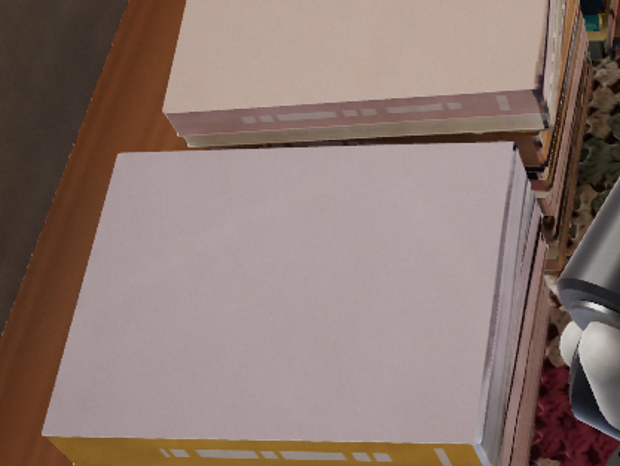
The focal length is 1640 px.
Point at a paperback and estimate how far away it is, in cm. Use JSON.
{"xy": [317, 8], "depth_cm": 93.0}
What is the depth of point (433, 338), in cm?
81.1
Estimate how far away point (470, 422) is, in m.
0.782
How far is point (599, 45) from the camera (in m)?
1.074
